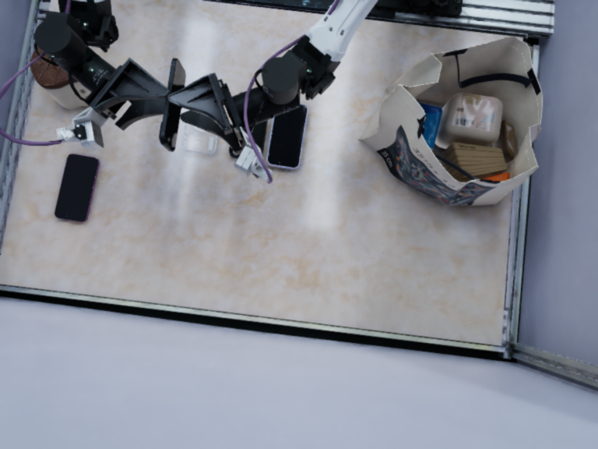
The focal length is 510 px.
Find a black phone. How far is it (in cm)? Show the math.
Pixel: (82, 178)
Endpoints: (70, 220), (84, 155)
Apparent span = √((84 − 70)² + (220 − 155)²) = 66 px
Physical span ≈ 14.6 cm
Depth = focal length × physical span / apparent span = 510 × 14.6 / 66 = 112.8 cm
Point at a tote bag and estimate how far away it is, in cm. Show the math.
Pixel: (487, 61)
Endpoints: (415, 64), (526, 178)
Apparent span = √((526 − 415)² + (178 − 64)²) = 159 px
Physical span ≈ 30.3 cm
Depth = focal length × physical span / apparent span = 510 × 30.3 / 159 = 97.2 cm
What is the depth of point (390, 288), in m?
1.102
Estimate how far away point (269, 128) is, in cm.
114.9
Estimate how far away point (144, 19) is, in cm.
118.3
